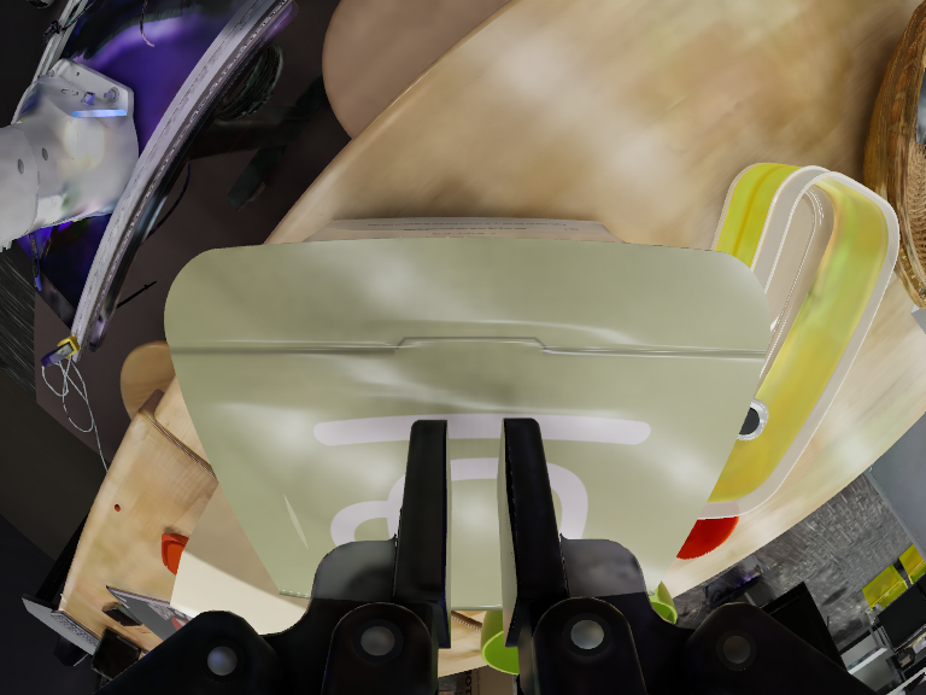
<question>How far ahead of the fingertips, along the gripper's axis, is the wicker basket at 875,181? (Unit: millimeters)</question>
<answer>Close to 133 millimeters.</answer>
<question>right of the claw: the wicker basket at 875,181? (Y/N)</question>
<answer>Y</answer>
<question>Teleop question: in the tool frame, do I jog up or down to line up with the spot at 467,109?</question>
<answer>In the gripper's own frame, pointing straight at the spot at 467,109 requires the gripper to move up.</answer>
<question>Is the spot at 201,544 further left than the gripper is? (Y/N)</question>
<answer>Y</answer>
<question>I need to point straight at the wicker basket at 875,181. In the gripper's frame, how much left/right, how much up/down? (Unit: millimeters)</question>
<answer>Go 257 millimeters right and 70 millimeters up.</answer>
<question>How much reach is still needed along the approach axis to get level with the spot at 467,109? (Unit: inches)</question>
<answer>6.9 inches.</answer>
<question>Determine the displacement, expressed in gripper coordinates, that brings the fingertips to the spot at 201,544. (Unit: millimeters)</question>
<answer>Move 195 millimeters left, 191 millimeters down and 86 millimeters forward.</answer>
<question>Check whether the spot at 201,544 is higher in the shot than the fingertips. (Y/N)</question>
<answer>N.</answer>
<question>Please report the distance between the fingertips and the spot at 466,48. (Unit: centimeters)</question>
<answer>roughly 20.5 centimeters</answer>
